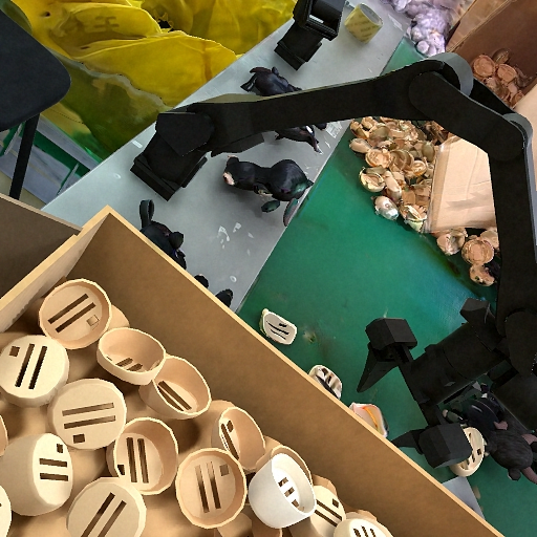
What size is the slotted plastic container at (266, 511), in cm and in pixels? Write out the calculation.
Physical span: about 5.1 cm
Edges: (262, 467), (298, 521)
Apparent span = sqrt((298 - 262)^2 + (521 - 467)^2) = 65 px
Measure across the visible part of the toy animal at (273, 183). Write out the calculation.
Physical span: about 12.1 cm
Edges: (229, 155), (298, 199)
Apparent span = sqrt((298 - 229)^2 + (199 - 155)^2) = 82 px
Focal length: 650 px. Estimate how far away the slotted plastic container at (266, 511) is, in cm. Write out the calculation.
Distance = focal length * physical span / apparent span = 650 * 5.1 / 65 = 51.0 cm
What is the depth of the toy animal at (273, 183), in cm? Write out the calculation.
Distance = focal length * physical span / apparent span = 650 * 12.1 / 82 = 95.9 cm
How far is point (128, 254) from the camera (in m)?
0.574
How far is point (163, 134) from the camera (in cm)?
76.5
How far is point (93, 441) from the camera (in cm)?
47.8
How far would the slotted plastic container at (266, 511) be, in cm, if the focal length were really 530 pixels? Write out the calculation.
Distance = focal length * physical span / apparent span = 530 * 5.1 / 65 = 41.6 cm
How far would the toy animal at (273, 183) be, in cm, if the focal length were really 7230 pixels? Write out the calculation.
Distance = focal length * physical span / apparent span = 7230 * 12.1 / 82 = 1066.9 cm
